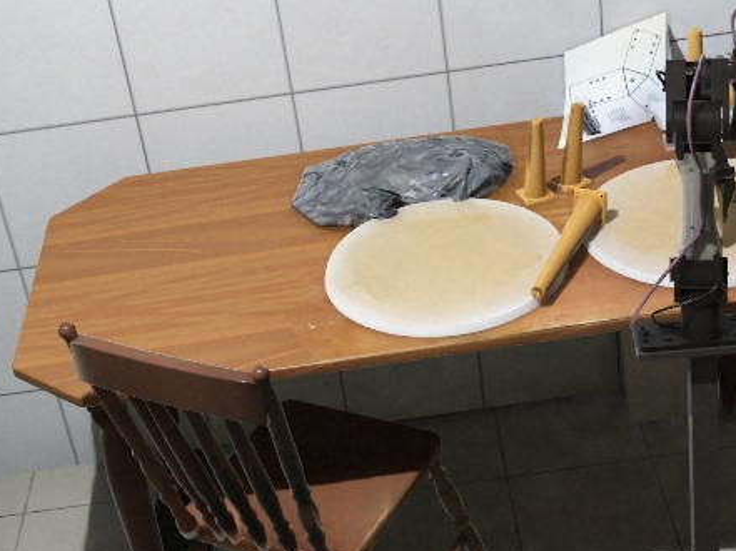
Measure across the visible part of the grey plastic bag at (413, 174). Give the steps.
Real span: about 45.0 cm
Opposite edges: (291, 207), (508, 149)
Apparent span = sqrt((508 - 291)^2 + (207 - 149)^2) = 225 px
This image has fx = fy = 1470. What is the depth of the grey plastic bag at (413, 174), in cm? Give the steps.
Depth = focal length * real span / apparent span = 1470 * 45.0 / 225 = 294.0 cm
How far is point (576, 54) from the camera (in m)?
3.011
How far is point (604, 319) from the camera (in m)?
2.418
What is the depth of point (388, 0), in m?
2.935
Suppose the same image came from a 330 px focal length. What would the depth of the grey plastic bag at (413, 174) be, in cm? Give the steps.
Depth = focal length * real span / apparent span = 330 * 45.0 / 225 = 66.0 cm
